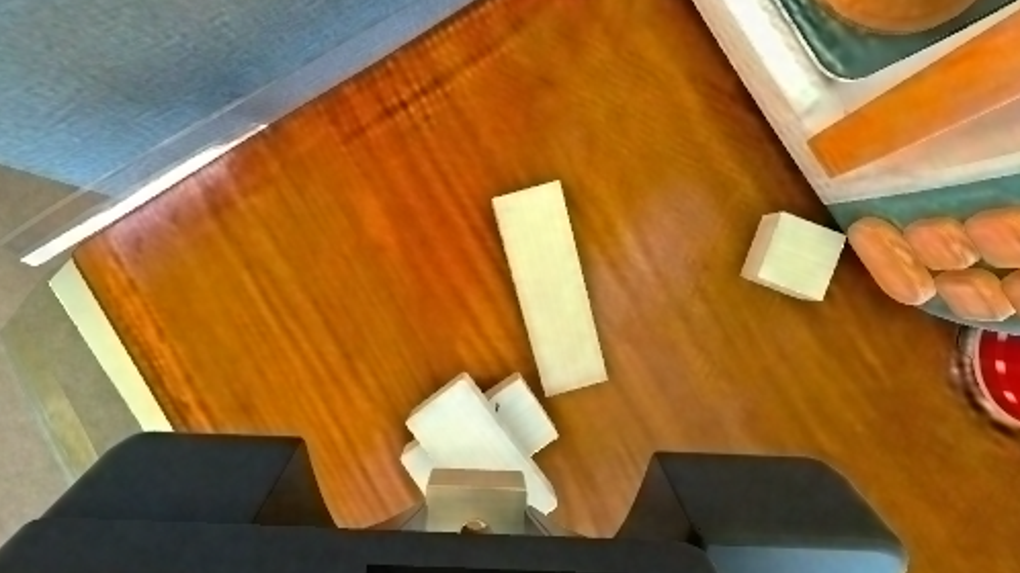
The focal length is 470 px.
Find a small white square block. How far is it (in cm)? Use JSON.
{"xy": [795, 260], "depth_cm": 19.8}
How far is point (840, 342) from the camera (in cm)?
21.2
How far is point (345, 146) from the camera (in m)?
0.21
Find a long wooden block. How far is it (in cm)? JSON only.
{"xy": [539, 287], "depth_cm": 20.3}
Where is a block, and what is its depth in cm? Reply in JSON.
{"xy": [519, 395], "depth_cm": 19.8}
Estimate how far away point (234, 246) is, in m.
0.21
